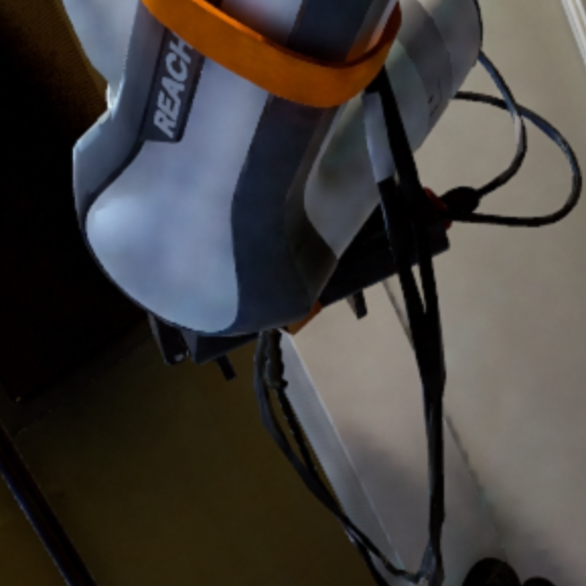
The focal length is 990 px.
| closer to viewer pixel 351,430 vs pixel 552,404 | pixel 351,430 |
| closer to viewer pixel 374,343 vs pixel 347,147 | pixel 347,147 |
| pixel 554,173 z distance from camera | 0.899 m |
